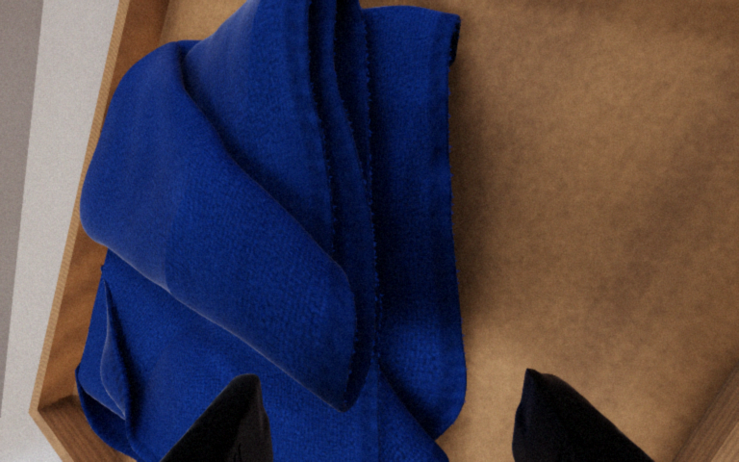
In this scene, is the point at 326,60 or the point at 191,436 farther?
the point at 326,60

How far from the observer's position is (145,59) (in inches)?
6.39

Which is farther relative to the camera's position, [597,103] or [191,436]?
[597,103]

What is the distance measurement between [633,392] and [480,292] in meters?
0.045

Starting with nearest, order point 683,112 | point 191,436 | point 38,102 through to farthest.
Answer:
1. point 191,436
2. point 683,112
3. point 38,102

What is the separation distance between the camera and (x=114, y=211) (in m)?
0.147

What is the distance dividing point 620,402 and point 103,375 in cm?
19.3

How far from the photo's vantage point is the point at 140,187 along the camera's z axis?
0.137 meters

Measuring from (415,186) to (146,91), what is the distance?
10.4cm

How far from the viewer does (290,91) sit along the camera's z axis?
0.349 ft

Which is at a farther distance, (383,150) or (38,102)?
(38,102)

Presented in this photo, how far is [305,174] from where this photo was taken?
11.3cm

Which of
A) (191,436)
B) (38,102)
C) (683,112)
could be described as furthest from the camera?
(38,102)

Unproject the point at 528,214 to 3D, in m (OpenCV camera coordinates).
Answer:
(0.045, -0.005, 0.118)

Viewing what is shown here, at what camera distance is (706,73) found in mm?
98

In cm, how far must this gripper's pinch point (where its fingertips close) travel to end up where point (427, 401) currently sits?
4.9

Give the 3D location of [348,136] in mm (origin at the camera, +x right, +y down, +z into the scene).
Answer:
(-5, -25, 109)

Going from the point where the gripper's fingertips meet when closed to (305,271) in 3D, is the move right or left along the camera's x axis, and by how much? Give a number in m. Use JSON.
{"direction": "left", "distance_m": 0.020}

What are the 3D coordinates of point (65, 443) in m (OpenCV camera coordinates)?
(-0.160, 0.112, 0.218)

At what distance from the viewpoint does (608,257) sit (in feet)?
0.356

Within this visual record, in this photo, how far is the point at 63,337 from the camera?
224 millimetres

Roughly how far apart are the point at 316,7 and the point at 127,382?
0.517 ft

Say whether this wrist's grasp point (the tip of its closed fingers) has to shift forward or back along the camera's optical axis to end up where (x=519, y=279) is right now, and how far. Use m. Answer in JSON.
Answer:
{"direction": "forward", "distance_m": 0.036}

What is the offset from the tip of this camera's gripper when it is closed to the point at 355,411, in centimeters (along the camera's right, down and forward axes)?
(-0.9, 1.7, 3.6)

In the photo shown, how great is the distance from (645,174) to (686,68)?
2.6 centimetres

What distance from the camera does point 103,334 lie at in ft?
0.604

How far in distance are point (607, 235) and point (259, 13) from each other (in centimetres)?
10.7
